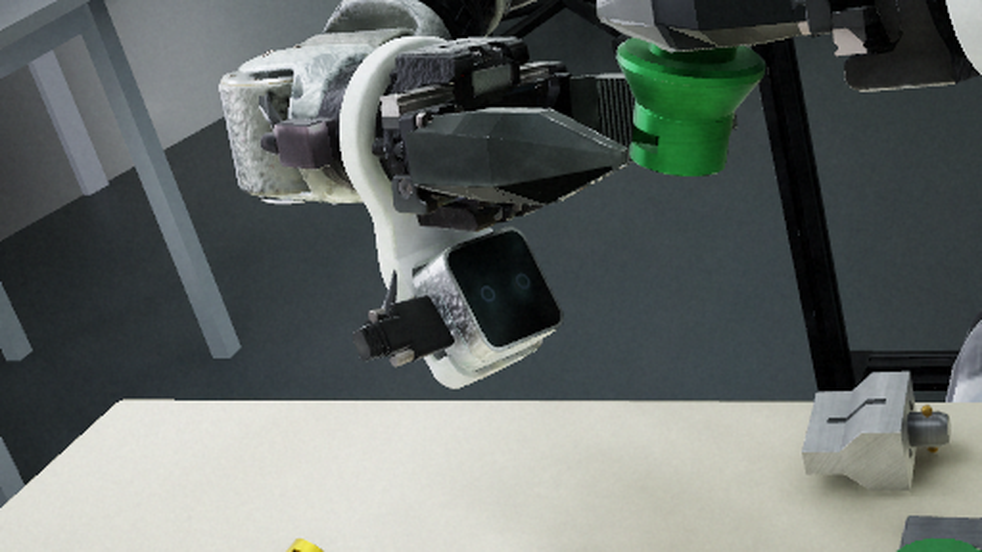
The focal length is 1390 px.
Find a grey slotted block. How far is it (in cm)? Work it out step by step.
Location: (867, 443)
Endpoints: (807, 431), (950, 431)
Apparent size = 950 - 807 = 143 px
Actual size ≈ 5.9 cm
Distance from the camera = focal length × actual size / apparent size = 1390 × 5.9 / 143 = 57.3 cm
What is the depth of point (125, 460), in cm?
78.7
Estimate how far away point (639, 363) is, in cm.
221.2
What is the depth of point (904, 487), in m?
0.580
